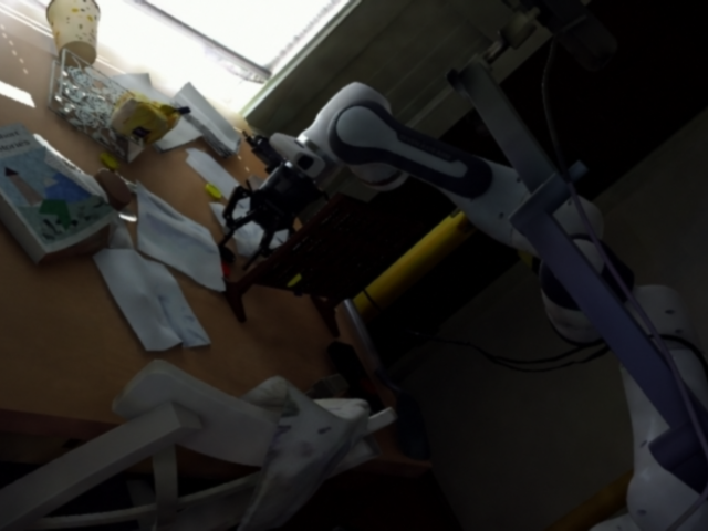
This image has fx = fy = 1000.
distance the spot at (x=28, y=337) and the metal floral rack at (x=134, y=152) 0.54 metres.
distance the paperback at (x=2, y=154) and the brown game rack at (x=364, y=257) 0.62 metres.
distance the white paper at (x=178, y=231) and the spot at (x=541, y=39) 1.27 metres.
